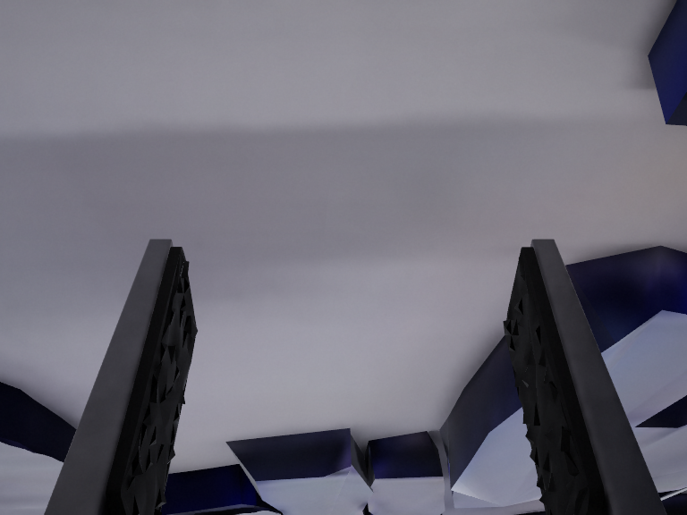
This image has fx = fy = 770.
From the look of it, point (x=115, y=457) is 0.11 m from the camera.
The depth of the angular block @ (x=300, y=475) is 0.43 m.
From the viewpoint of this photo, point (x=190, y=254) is 0.24 m away.
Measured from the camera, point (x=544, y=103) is 0.19 m away.
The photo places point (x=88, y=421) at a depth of 0.11 m.
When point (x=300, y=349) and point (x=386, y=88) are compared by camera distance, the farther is point (x=300, y=349).
